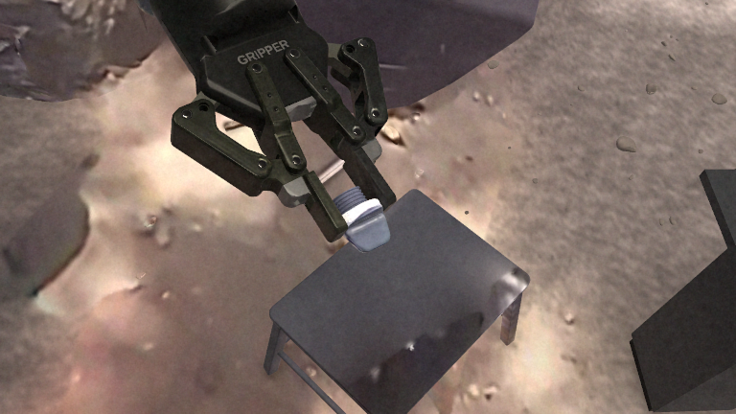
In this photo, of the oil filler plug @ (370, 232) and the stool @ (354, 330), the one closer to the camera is the oil filler plug.
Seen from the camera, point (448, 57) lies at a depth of 94 cm.
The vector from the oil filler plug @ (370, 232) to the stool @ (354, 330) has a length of 37 cm.
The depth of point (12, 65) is 106 cm.
